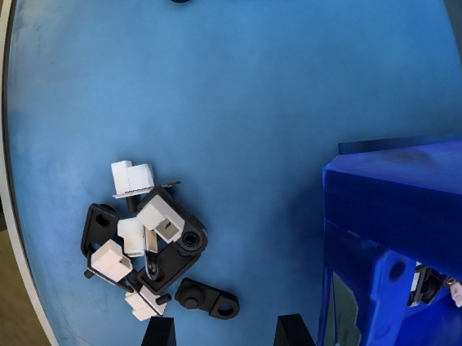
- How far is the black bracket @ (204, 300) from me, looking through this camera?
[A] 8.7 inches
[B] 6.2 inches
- [B] 6.2 inches
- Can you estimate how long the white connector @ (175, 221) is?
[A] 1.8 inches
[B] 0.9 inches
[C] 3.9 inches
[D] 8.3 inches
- [A] 1.8 inches
